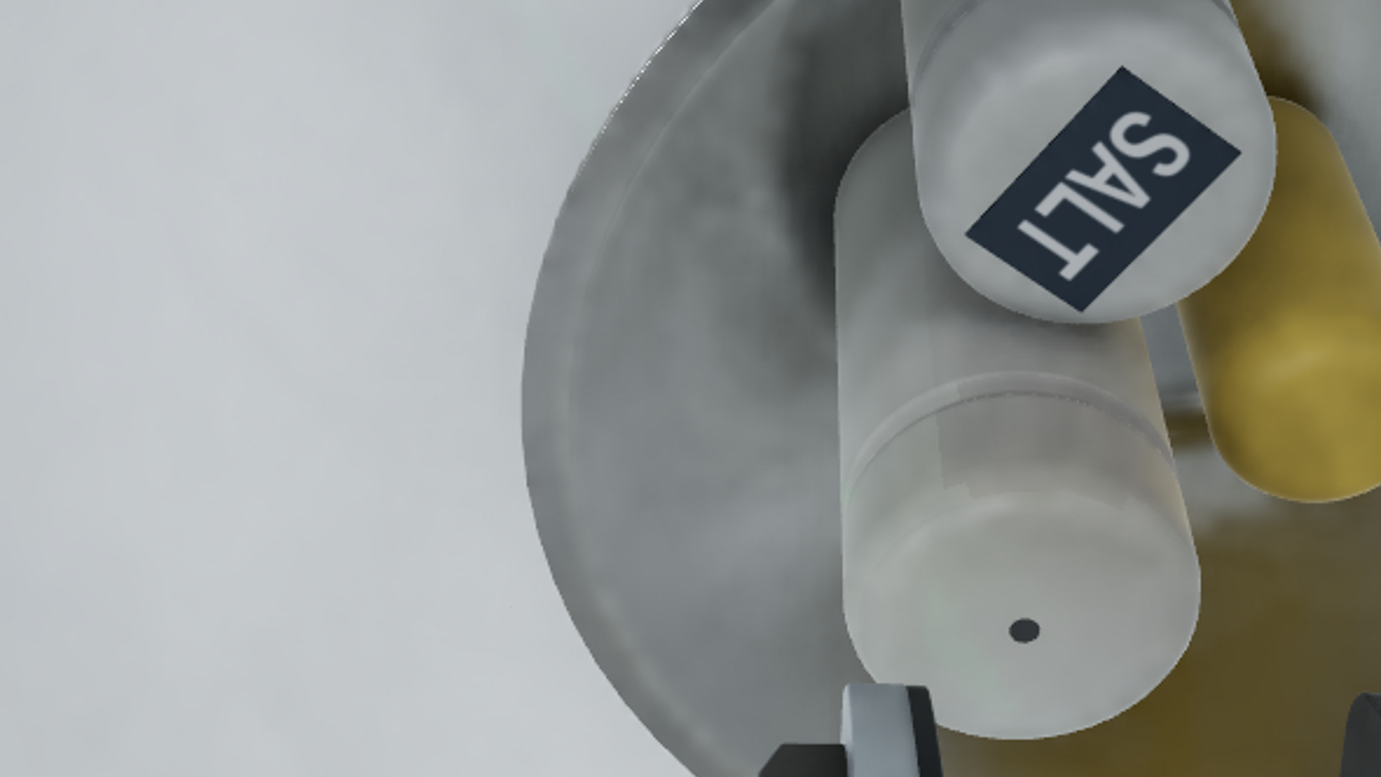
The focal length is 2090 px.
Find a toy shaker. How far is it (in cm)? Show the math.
Position in the image: (1120, 157)
Endpoints: (911, 103), (1256, 71)
Size in the image = sqrt((1256 - 911)**2 + (103 - 71)**2) = 346 px
Real size ~ 3.6 cm
Depth = focal length * real size / size in the image = 2090 * 3.6 / 346 = 21.7 cm
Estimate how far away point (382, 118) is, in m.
0.285
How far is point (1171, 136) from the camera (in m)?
0.210
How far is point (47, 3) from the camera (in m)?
0.277
